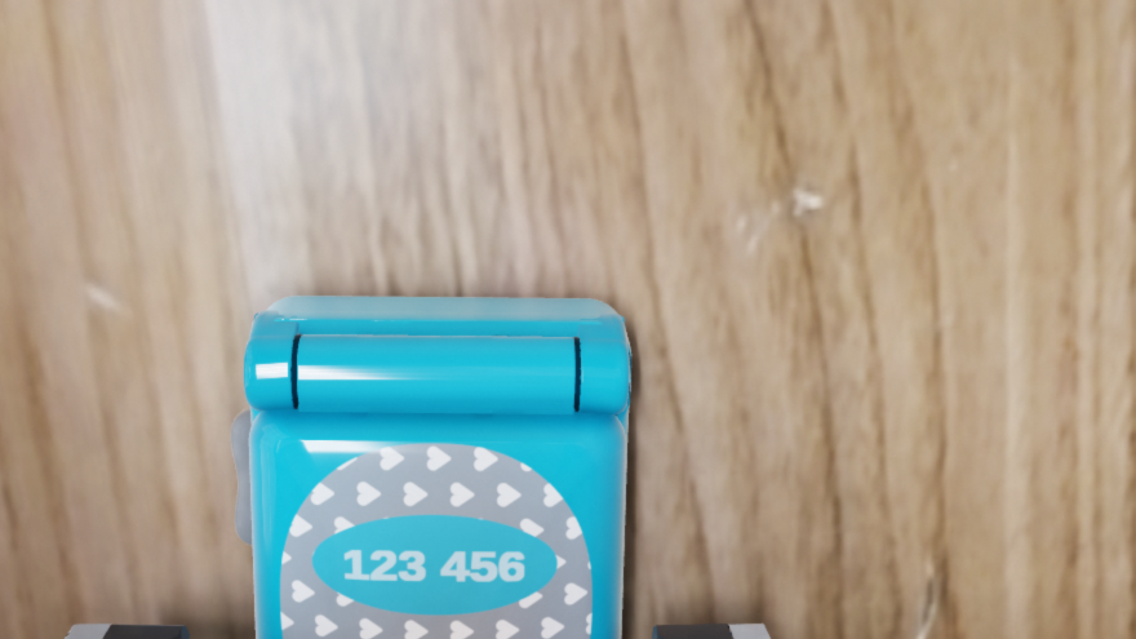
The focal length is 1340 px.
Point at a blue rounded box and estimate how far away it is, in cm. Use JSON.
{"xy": [435, 474], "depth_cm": 16.9}
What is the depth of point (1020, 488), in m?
0.198
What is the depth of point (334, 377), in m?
0.169
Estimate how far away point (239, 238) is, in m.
0.189
